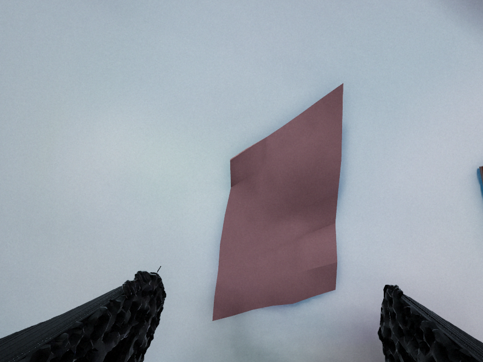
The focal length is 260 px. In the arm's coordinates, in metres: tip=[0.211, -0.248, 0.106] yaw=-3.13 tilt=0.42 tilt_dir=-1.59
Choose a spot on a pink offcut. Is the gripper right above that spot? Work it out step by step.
Pink offcut: at (298, 168)
Where the gripper would land: (270, 259)
Error right in the image ≈ 0.012 m
Error up in the image ≈ 0.050 m
Image right, in the arm's axes = (cos(yaw), sin(yaw)) = (cos(-3.13), sin(-3.13)) = (-1.000, -0.012)
Image up, in the arm's axes = (-sin(yaw), cos(yaw)) = (0.012, -1.000)
Move = error right * image right + error up * image up = 0.012 * (-1.000, -0.012) + 0.050 * (0.012, -1.000) = (-0.011, -0.050) m
Goal = tip + move = (0.211, -0.248) + (-0.011, -0.050) = (0.200, -0.298) m
Distance to move = sqrt((-0.011)^2 + (-0.050)^2) = 0.051 m
Lined up (within 0.02 m)? 0.051 >= 0.02, so no
